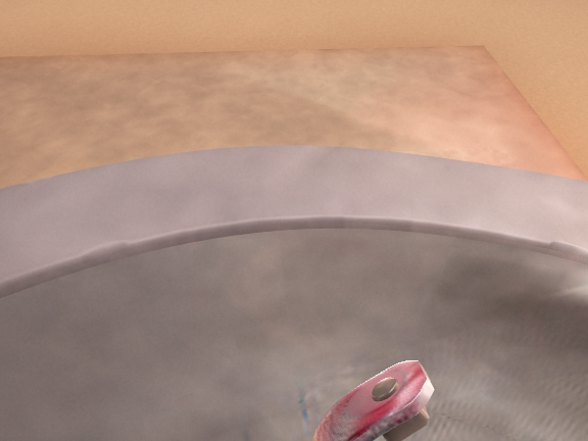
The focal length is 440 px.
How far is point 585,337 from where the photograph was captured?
0.404 ft

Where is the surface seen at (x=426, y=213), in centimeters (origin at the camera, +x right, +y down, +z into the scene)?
(3.6, -0.2, 11.9)

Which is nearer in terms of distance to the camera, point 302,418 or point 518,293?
point 518,293

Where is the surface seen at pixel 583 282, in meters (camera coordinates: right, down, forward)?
(0.078, 0.017, 0.115)

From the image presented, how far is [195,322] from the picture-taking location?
128 millimetres

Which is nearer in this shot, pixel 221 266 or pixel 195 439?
pixel 221 266

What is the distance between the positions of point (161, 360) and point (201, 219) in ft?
0.150

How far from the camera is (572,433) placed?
13.8 centimetres

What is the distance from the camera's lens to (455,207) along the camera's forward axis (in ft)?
0.397

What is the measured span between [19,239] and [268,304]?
0.065m

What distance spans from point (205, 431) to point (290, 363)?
0.034 metres

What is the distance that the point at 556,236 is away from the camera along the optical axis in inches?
4.51

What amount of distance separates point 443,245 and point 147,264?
78 mm

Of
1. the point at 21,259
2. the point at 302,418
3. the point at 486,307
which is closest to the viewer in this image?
the point at 21,259

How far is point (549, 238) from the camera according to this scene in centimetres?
11.4

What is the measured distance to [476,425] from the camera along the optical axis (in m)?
0.150

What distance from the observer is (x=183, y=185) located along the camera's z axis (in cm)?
12.3

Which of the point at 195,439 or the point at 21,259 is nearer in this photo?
the point at 21,259

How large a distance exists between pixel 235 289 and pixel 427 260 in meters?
0.055

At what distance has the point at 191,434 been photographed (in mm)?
144

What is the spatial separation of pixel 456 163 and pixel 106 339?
112mm

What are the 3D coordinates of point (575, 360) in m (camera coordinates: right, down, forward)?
(0.085, 0.042, 0.128)

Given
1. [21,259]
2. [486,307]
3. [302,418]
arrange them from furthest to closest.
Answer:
[302,418], [486,307], [21,259]
